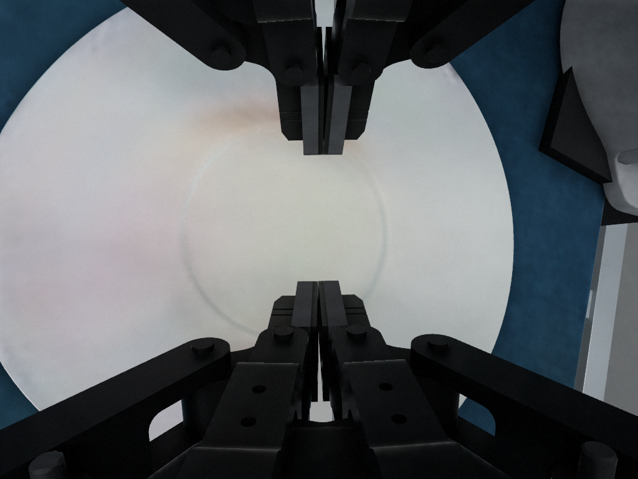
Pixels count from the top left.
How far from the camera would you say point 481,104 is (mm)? It's 241mm away.
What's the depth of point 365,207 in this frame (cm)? About 21.1cm from the camera.
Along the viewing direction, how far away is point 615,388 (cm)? 121.9cm or so.
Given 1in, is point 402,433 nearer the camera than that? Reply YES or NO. NO
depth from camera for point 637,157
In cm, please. About 24.5cm from the camera.
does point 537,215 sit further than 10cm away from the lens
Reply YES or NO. YES
